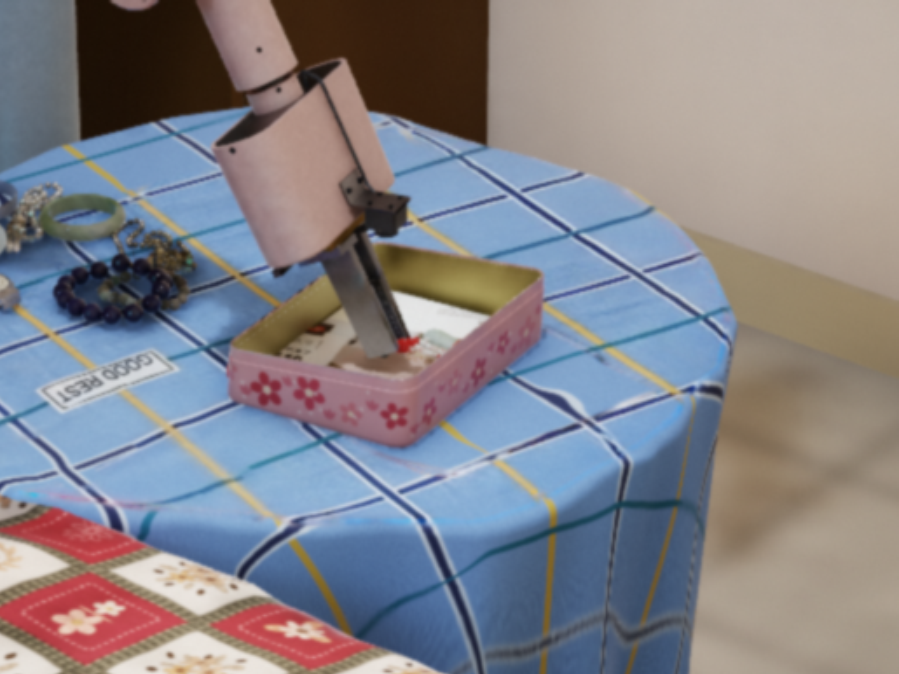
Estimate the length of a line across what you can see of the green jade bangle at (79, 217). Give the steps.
True span ~ 6.6 cm
Opposite edges: (38, 217), (125, 217)
Span in the image = 125 - 38 = 87 px
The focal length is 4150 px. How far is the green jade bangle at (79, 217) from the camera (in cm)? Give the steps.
Distance from the camera = focal length * true span / span in the image = 4150 * 6.6 / 87 = 314.8 cm
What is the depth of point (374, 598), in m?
2.812
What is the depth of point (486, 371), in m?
2.933
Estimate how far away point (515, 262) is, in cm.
311.6
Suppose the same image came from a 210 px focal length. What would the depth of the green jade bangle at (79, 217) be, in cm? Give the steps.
Distance from the camera = focal length * true span / span in the image = 210 * 6.6 / 87 = 15.9 cm
